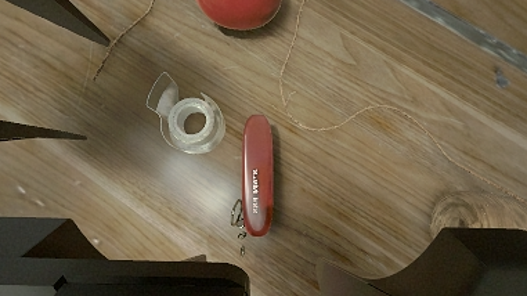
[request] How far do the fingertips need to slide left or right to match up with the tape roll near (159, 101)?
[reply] 4.3 inches to the left.
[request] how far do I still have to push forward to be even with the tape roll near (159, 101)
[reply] Approx. 5.4 inches.
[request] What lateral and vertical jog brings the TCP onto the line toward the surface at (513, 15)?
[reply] 10.9 inches to the right, 6.2 inches up.
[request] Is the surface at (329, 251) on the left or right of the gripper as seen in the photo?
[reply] Right.
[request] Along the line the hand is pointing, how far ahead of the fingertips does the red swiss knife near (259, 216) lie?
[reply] Approx. 2.0 inches.
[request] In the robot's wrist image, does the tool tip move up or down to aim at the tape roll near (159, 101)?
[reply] Up.
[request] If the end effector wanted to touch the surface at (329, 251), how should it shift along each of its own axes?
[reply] 2.6 inches to the right, 2.1 inches down, 2.3 inches forward.
